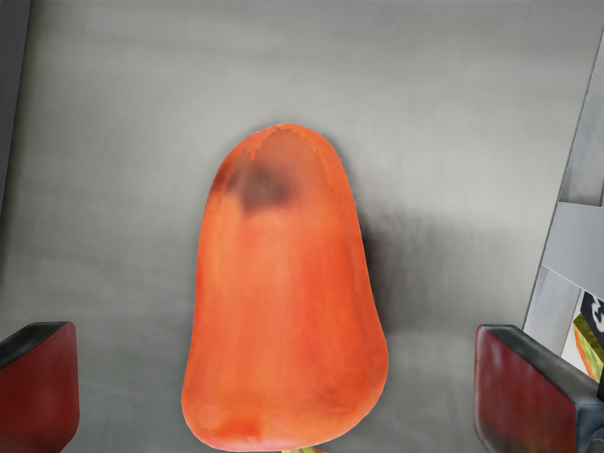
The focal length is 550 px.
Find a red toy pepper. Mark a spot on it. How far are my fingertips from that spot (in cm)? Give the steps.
Where the fingertips would meet: at (277, 349), depth ≈ 11.3 cm
Red toy pepper: at (283, 232), depth ≈ 11.9 cm
Ahead = object depth − fingertip depth = 11.9 − 11.3 = 0.6 cm
Right of the fingertips ≈ 0.1 cm
Down from the fingertips ≈ -2.4 cm
Total distance = √(ahead² + right² + down²) = √(0.6² + 0.1² + (-2.4)²) = 2.5 cm
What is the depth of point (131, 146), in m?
0.17
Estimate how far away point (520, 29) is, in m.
0.14
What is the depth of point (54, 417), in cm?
9.4
